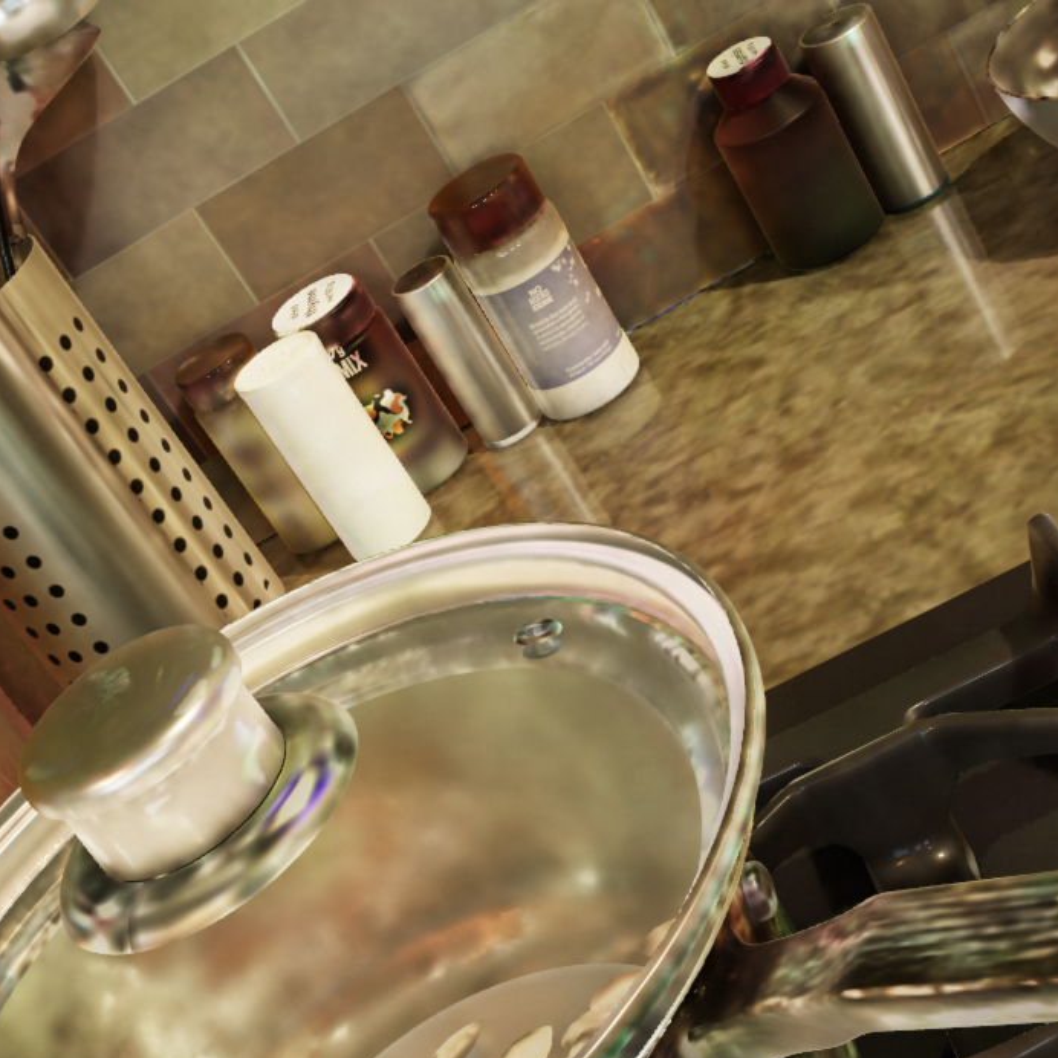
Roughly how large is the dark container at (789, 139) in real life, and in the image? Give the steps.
Physical size ~ 7.2 cm
Opposite edges: (760, 100), (843, 257)
Size in the image = sqrt((843 - 760)**2 + (257 - 100)**2) = 178 px
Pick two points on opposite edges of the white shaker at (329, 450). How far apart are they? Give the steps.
Physical size ~ 3.7 cm
Opposite edges: (295, 473), (372, 422)
Size in the image = sqrt((372 - 295)**2 + (473 - 422)**2) = 92 px
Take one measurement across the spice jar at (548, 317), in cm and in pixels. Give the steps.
Physical size ~ 4.5 cm
Opposite edges: (503, 345), (599, 287)
Size in the image = sqrt((599 - 503)**2 + (345 - 287)**2) = 112 px
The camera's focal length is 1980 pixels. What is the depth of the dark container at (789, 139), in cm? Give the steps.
Depth = focal length * physical size / size in the image = 1980 * 7.2 / 178 = 80.1 cm
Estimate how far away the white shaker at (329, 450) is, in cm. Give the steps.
Depth = focal length * physical size / size in the image = 1980 * 3.7 / 92 = 79.6 cm
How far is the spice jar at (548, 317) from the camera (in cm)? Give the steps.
Depth = focal length * physical size / size in the image = 1980 * 4.5 / 112 = 79.6 cm
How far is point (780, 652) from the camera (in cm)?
61.3
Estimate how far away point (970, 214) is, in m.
0.772
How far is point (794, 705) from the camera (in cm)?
58.3
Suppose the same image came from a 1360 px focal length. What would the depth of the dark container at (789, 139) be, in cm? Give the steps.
Depth = focal length * physical size / size in the image = 1360 * 7.2 / 178 = 55.0 cm
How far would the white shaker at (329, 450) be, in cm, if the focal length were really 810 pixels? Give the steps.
Depth = focal length * physical size / size in the image = 810 * 3.7 / 92 = 32.6 cm
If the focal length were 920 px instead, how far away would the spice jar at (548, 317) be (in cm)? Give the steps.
Depth = focal length * physical size / size in the image = 920 * 4.5 / 112 = 37.0 cm
